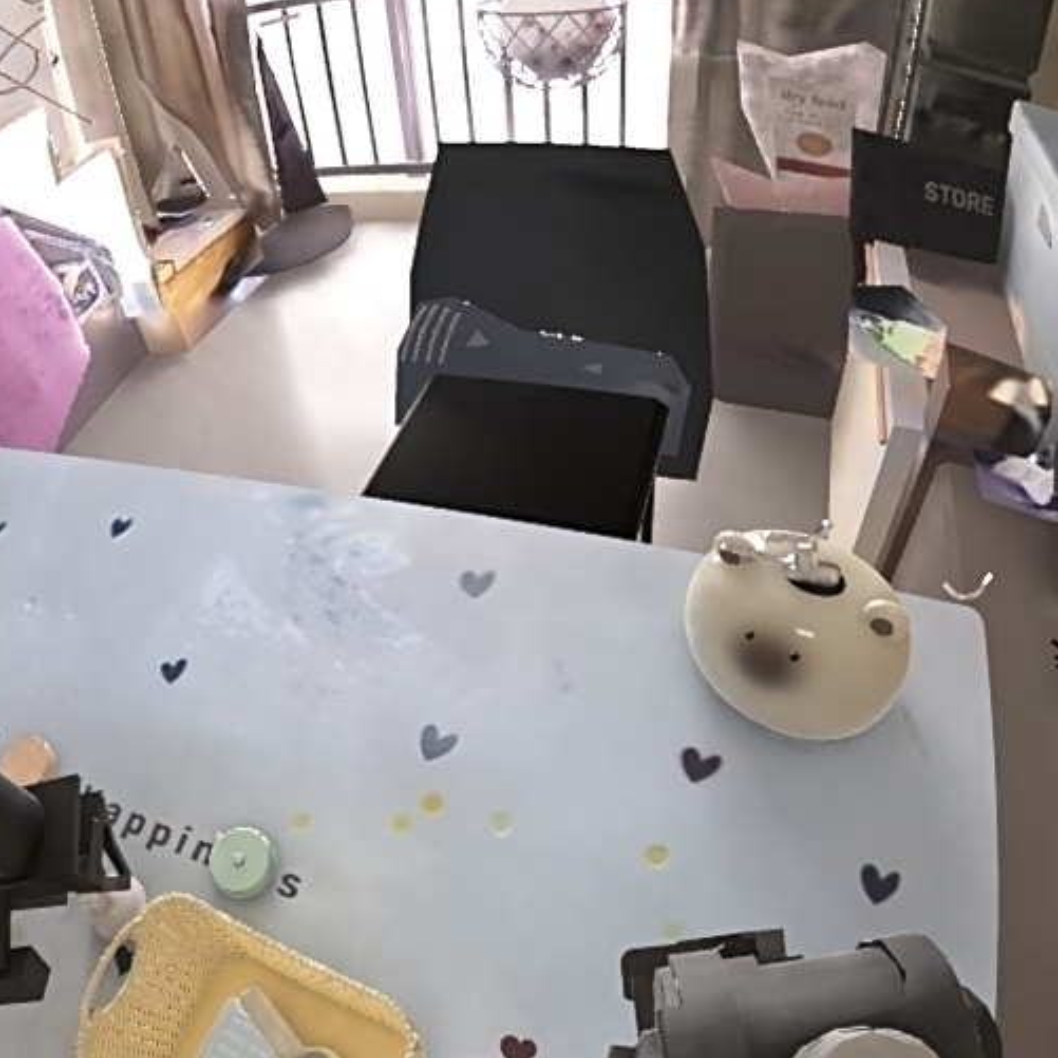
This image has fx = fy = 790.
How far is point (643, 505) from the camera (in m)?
1.13
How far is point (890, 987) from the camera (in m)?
0.14
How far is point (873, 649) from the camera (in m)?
0.51
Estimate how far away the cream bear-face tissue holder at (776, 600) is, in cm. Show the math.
Actual size: about 16.9 cm
Edge pixels: (714, 542), (878, 718)
Apparent size = sqrt((878 - 714)^2 + (718 - 542)^2) = 241 px
Depth = focal length * actual size / apparent size = 790 * 16.9 / 241 = 55.4 cm
